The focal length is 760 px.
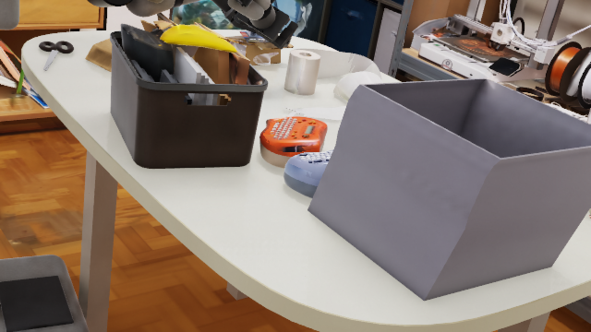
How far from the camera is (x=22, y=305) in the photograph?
1.807m

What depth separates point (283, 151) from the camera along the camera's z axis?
1333 mm

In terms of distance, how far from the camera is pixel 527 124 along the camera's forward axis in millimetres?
1197

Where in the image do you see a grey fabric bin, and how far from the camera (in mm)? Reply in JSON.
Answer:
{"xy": [488, 184], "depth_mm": 952}

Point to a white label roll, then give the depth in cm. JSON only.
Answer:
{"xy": [310, 61], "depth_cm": 171.7}

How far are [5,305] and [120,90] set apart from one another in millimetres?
744

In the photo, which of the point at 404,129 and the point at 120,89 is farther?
the point at 120,89

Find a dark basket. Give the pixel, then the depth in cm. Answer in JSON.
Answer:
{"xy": [178, 124], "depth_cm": 124.8}

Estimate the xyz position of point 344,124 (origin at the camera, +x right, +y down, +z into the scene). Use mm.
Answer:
(74, -63, 1139)

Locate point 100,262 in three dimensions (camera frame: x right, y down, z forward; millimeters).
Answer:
(-504, 249, 1961)

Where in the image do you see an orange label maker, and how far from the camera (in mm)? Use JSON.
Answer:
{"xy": [295, 136], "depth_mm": 1360}

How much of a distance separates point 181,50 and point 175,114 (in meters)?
0.164

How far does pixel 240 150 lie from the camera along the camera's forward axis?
1.318 meters

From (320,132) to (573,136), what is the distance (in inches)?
17.78

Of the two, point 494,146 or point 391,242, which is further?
point 494,146

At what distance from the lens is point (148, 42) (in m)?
1.342

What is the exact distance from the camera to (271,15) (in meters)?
1.626

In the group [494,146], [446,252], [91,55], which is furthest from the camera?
[91,55]

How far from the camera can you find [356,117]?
1117 mm

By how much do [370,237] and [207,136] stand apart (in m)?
0.344

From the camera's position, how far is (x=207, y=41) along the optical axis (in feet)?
4.350
